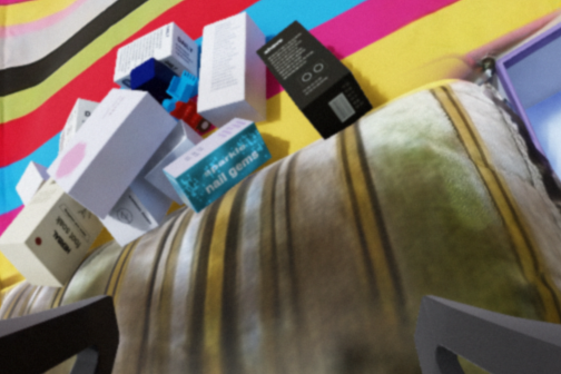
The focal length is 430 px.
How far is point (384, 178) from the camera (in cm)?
21.0
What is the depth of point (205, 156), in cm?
27.8
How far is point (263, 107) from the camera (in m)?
0.329
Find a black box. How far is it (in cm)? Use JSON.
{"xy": [320, 87], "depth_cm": 25.3}
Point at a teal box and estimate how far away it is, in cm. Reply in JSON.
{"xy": [213, 178], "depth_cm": 28.4}
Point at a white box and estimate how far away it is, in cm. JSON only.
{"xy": [117, 149], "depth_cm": 27.1}
